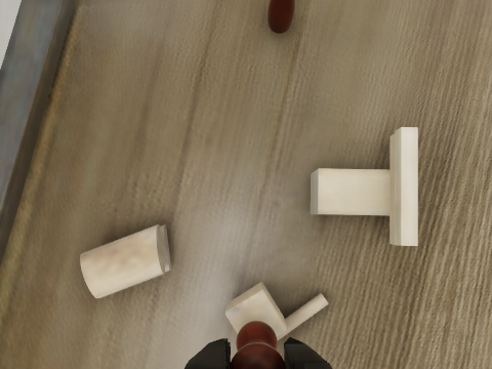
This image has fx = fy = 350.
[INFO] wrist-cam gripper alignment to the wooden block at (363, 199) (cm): right: 6.9, up: 8.6
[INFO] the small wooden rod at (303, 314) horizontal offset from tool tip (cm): right: 3.3
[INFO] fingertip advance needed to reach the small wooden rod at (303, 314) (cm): 5.8
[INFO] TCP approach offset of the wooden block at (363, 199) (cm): 3.6
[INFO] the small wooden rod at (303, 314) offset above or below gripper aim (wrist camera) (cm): up: 0.8
